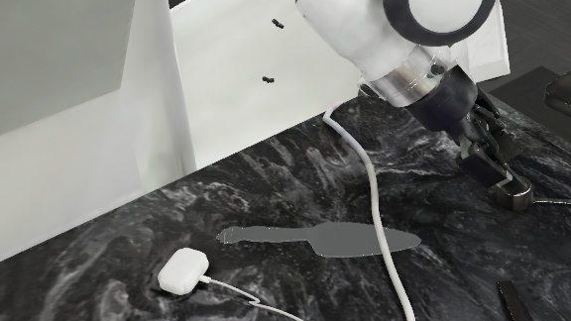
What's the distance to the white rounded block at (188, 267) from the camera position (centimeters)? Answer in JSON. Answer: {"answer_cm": 88.3}
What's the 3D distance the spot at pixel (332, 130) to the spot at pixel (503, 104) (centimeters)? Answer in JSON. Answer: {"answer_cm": 24.7}
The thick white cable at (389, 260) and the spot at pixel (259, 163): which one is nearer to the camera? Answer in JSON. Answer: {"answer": "thick white cable at (389, 260)"}
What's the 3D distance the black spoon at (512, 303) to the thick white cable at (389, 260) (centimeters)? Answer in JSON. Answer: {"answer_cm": 13.9}
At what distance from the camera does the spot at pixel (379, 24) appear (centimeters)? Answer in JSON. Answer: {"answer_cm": 79.4}
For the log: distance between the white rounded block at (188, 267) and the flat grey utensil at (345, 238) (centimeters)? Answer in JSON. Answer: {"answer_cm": 18.7}
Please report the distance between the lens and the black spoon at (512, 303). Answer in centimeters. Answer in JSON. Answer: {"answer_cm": 83.1}
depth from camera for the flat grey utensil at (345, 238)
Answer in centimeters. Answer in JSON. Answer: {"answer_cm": 92.9}
